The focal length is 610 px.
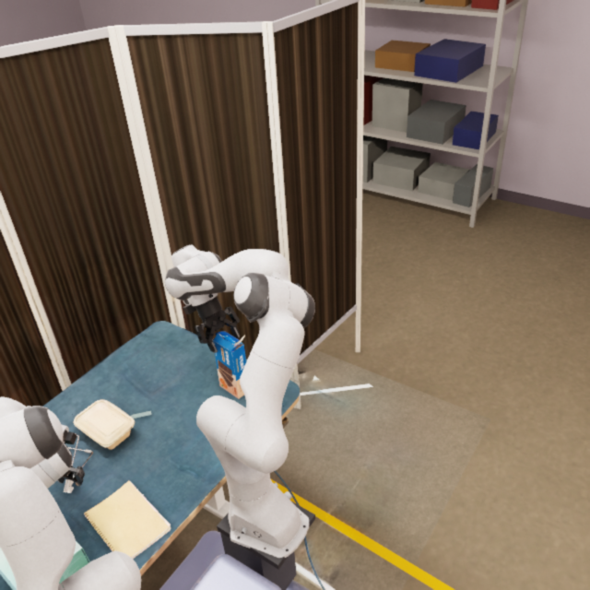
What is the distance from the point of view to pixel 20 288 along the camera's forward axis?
2247 millimetres

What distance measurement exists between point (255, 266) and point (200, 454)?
664mm

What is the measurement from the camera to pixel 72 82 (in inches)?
79.20

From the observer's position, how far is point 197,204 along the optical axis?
2.36 m

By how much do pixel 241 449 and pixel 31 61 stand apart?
1.40m

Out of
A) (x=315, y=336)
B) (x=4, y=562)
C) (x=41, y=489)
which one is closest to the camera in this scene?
(x=41, y=489)

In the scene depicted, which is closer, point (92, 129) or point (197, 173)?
point (92, 129)

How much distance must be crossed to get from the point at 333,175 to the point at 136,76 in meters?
0.85

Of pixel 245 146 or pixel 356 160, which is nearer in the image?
pixel 245 146

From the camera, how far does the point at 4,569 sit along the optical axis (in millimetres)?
1480

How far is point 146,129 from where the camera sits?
219.8 cm

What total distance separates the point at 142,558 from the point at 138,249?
1244 millimetres

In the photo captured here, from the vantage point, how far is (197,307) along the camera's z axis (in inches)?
74.50

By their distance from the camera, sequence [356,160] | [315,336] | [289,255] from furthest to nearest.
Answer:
[315,336], [356,160], [289,255]

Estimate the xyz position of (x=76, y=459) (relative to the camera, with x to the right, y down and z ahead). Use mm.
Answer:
(-663, 500, 1858)

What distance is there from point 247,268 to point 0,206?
104.2 centimetres

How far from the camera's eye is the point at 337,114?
2380 millimetres

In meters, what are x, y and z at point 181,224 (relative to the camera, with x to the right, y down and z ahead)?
(-0.451, -0.280, 2.423)

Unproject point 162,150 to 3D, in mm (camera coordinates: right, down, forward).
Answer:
(-485, -529, 2240)

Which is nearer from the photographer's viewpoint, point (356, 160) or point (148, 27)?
point (148, 27)

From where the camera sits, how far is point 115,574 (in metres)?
1.14

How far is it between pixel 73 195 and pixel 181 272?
73.0 cm

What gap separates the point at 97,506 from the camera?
5.608ft
